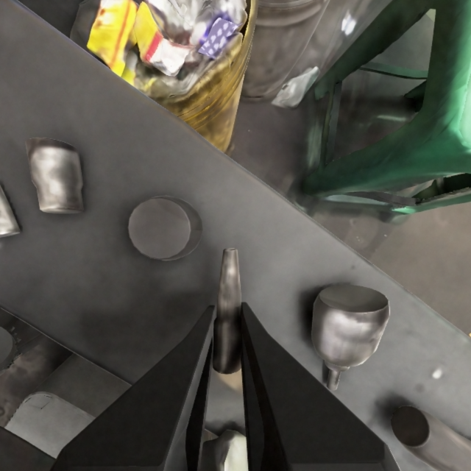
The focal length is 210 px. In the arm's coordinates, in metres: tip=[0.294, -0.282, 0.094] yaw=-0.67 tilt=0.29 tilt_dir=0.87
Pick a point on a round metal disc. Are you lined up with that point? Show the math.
Round metal disc: pixel (163, 228)
Spot straight below the gripper: (227, 289)
Offset right in the picture ≈ -0.039 m
Offset up in the picture ≈ 0.042 m
Picture right, in the arm's axes = (cos(yaw), sin(yaw)) = (cos(-0.67), sin(-0.67)) = (0.784, -0.621)
Picture up, in the arm's axes = (-sin(yaw), cos(yaw)) = (0.621, 0.784)
Move = offset right * picture right + offset up * picture up = -0.039 * (0.784, -0.621) + 0.042 * (0.621, 0.784) = (-0.004, 0.057) m
New position = tip + move = (0.294, -0.282) + (-0.004, 0.057) = (0.290, -0.225) m
Distance to move = sqrt((-0.004)^2 + 0.057^2) = 0.057 m
Lined up (within 0.02 m)? 0.057 >= 0.02, so no
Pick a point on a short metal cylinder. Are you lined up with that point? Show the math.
Short metal cylinder: pixel (52, 168)
Spot straight below the gripper: (227, 289)
Offset right in the picture ≈ -0.097 m
Offset up in the picture ≈ 0.074 m
Picture right, in the arm's axes = (cos(yaw), sin(yaw)) = (cos(-0.67), sin(-0.67)) = (0.784, -0.621)
Picture up, in the arm's axes = (-sin(yaw), cos(yaw)) = (0.621, 0.784)
Move = offset right * picture right + offset up * picture up = -0.097 * (0.784, -0.621) + 0.074 * (0.621, 0.784) = (-0.030, 0.118) m
New position = tip + move = (0.294, -0.282) + (-0.030, 0.118) = (0.264, -0.164) m
Distance to move = sqrt((-0.030)^2 + 0.118^2) = 0.122 m
Lined up (within 0.02 m)? 0.122 >= 0.02, so no
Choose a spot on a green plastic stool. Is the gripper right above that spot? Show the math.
Green plastic stool: pixel (447, 87)
Spot straight below the gripper: (227, 289)
Offset right in the picture ≈ 0.271 m
Offset up in the picture ≈ 0.217 m
Picture right, in the arm's axes = (cos(yaw), sin(yaw)) = (cos(-0.67), sin(-0.67)) = (0.784, -0.621)
Picture up, in the arm's axes = (-sin(yaw), cos(yaw)) = (0.621, 0.784)
Move = offset right * picture right + offset up * picture up = 0.271 * (0.784, -0.621) + 0.217 * (0.621, 0.784) = (0.347, 0.002) m
New position = tip + move = (0.294, -0.282) + (0.347, 0.002) = (0.641, -0.280) m
Distance to move = sqrt(0.347^2 + 0.002^2) = 0.347 m
Lined up (within 0.02 m)? 0.347 >= 0.02, so no
